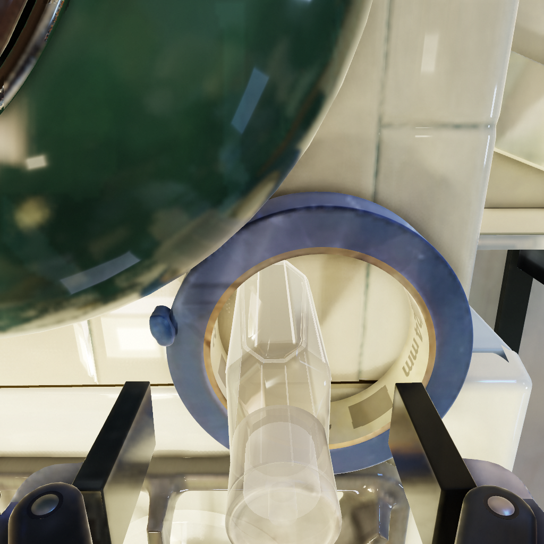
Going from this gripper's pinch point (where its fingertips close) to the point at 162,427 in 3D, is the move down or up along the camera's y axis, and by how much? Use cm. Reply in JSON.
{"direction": "down", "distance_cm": 3.5}

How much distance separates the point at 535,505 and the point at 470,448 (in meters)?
0.14

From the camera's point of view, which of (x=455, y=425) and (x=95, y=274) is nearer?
(x=95, y=274)

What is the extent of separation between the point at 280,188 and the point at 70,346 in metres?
0.11

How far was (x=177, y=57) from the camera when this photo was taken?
2.82 inches

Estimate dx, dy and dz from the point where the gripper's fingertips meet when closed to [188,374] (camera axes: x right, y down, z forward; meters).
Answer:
(-0.030, -0.001, 0.029)

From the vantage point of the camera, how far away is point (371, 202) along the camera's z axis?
0.536ft

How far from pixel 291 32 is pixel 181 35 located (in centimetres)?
2.0

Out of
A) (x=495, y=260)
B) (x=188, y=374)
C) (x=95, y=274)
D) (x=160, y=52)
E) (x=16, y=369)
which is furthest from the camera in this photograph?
(x=495, y=260)

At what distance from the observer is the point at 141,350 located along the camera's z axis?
0.19 m

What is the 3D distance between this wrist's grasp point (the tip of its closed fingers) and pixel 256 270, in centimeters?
4.1

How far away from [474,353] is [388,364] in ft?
0.19

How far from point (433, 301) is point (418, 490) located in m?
0.07

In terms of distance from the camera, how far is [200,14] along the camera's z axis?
0.07m

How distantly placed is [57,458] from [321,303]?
0.487 ft

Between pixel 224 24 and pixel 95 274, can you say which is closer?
pixel 224 24

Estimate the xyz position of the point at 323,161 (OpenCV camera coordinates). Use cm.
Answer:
(1.8, -3.9, 16.1)

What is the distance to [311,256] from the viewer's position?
6.86 inches

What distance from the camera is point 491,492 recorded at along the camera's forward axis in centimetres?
8.3

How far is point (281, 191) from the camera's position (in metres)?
0.17

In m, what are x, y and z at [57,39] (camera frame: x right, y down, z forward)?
(-0.031, -0.034, 0.065)

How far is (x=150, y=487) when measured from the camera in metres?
0.21

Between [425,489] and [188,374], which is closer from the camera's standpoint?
[425,489]

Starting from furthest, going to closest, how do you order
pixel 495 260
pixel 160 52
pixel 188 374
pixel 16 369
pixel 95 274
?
pixel 495 260
pixel 16 369
pixel 188 374
pixel 95 274
pixel 160 52

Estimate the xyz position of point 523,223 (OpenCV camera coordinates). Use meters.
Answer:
(0.173, -0.033, 0.311)

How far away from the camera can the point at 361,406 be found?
18.8 centimetres

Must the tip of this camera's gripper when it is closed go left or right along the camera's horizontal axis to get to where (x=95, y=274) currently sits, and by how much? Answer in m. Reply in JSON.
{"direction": "left", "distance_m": 0.037}
